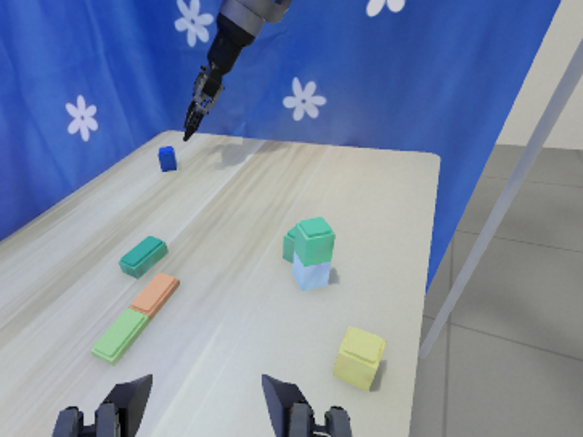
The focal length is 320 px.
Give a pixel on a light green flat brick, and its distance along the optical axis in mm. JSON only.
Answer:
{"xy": [127, 334], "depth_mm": 297}

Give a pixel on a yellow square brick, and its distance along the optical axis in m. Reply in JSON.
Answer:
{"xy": [355, 370], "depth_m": 0.284}

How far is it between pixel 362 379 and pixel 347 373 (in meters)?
0.012

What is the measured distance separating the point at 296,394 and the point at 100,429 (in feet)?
0.289

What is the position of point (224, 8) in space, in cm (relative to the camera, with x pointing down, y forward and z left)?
(-31.3, 52.0, 11.7)

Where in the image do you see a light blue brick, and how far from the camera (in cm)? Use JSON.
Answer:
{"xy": [307, 275], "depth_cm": 37.6}

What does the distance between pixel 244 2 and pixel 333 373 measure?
0.521 metres

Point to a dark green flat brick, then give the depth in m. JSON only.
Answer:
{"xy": [154, 246], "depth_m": 0.406}

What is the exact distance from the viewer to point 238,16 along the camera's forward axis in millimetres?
518

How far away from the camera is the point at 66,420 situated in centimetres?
8.5

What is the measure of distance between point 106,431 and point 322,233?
0.286 metres

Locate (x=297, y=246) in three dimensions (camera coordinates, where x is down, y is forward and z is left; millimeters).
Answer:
(36, 375, 2)

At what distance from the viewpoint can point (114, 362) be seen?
0.278 m

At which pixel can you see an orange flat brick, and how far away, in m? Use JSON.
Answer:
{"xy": [161, 289], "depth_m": 0.353}

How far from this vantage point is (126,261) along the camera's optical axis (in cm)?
37.8

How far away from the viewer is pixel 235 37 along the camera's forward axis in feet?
1.754

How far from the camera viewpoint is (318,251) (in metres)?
0.361

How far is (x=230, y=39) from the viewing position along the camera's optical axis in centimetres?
53.8

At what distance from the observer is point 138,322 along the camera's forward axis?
31.2 cm
